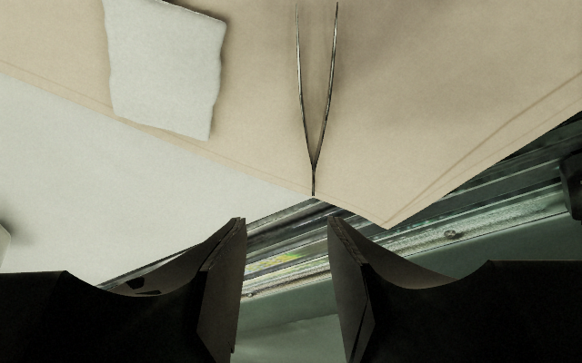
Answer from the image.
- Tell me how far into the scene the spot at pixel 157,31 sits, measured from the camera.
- 14.8 centimeters
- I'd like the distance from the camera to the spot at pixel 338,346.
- 57.8 centimeters
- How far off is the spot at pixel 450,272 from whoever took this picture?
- 34.6 centimeters
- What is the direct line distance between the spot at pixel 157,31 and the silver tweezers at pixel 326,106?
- 9.0 centimeters
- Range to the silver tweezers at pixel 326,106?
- 17.7 centimeters
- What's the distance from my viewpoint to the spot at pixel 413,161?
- 22.0 centimeters
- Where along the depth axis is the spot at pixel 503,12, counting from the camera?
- 14.6 centimeters
